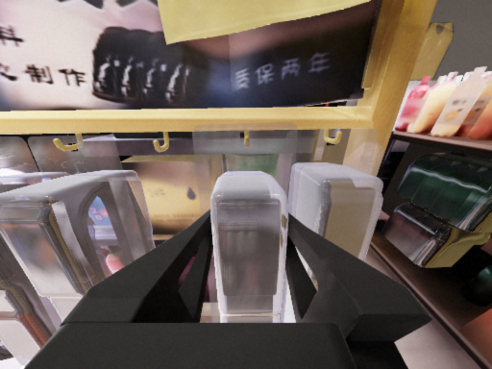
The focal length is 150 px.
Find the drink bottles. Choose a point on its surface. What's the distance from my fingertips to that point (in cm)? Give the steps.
Where the fingertips would meet: pixel (246, 214), depth ≈ 11.6 cm
Drink bottles: pixel (475, 95), depth ≈ 66.2 cm
Ahead = object depth − fingertip depth = 66.2 − 11.6 = 54.6 cm
Right of the fingertips ≈ 103.8 cm
Down from the fingertips ≈ -42.6 cm
Straight-line distance = √(ahead² + right² + down²) = √(54.6² + 103.8² + (-42.6)²) = 124.8 cm
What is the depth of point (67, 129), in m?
0.135
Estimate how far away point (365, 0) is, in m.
0.106
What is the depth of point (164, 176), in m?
0.307
